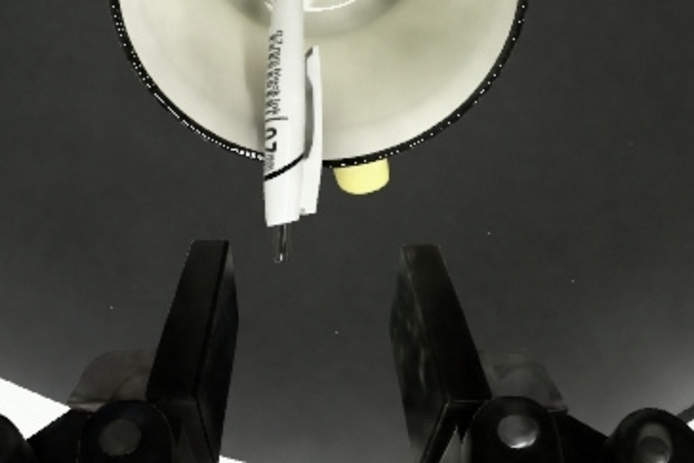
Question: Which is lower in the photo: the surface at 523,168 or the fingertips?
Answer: the fingertips

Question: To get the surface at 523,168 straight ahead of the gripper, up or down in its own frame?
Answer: down

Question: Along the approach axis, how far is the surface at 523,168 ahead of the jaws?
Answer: around 139 mm

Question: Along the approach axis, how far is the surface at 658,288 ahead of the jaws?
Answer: around 157 mm

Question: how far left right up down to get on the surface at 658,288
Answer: right by 270 mm / down by 153 mm

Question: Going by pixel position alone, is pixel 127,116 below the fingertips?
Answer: no

